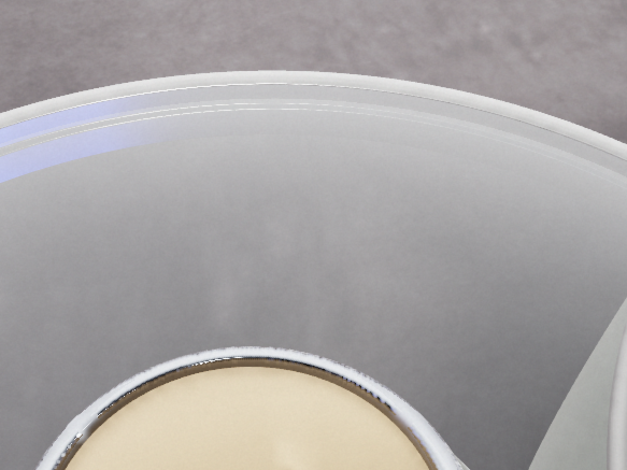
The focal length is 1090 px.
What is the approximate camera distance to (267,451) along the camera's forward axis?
104mm

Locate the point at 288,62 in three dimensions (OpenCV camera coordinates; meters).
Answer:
(-0.010, -0.066, 0.422)

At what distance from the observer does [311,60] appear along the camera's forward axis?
0.42m

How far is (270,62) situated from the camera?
0.42 m

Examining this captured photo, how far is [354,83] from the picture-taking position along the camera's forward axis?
0.21 m

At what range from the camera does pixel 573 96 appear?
41.7 centimetres

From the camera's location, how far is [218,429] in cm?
10.5

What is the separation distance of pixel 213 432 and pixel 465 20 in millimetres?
356

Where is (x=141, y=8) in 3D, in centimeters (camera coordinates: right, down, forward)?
(-6.8, -9.0, 43.7)

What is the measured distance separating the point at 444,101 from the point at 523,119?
0.01 metres

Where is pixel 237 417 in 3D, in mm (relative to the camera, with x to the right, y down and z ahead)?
(-8, 18, 106)

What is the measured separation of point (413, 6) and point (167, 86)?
9.92 inches

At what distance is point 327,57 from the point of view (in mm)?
424

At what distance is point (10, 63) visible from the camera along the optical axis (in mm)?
417

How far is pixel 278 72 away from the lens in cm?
21.1
